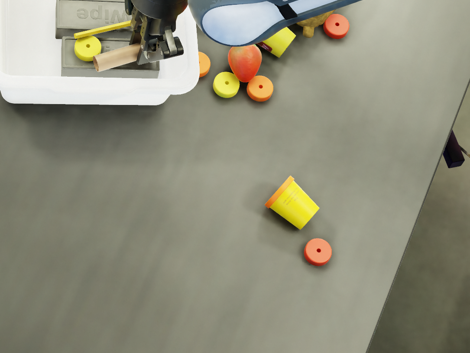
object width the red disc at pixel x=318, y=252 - 0.03 metres
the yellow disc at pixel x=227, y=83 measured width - 0.03 metres
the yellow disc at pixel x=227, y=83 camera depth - 2.09 metres
